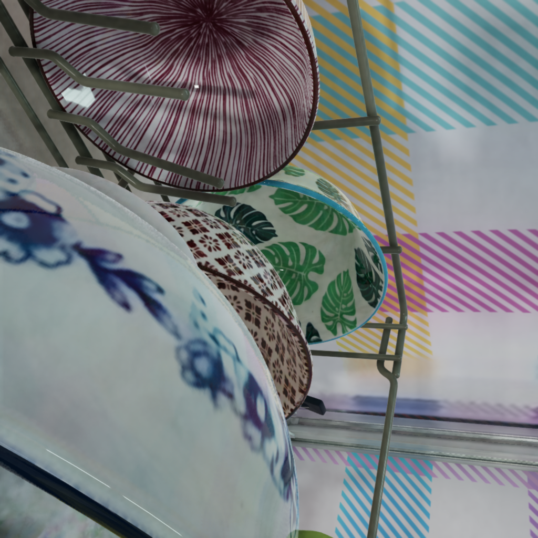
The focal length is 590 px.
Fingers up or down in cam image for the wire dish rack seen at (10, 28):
Up
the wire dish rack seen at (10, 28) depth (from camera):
8.9 inches
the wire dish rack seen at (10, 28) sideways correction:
Left by 4.2 inches
